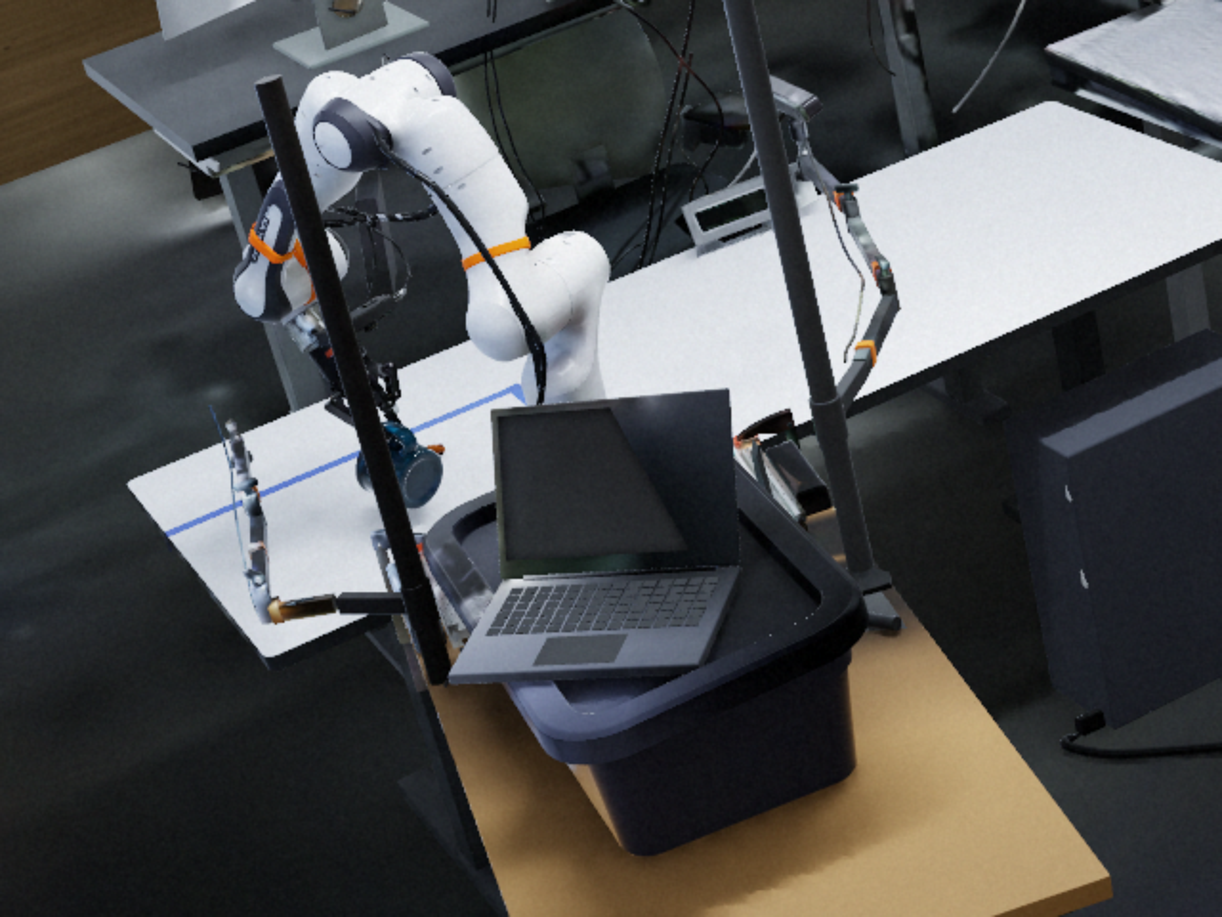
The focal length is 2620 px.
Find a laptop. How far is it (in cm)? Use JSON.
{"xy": [631, 476], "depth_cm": 312.6}
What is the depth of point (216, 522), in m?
4.180
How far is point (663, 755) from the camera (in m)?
2.921
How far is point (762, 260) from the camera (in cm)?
458.8
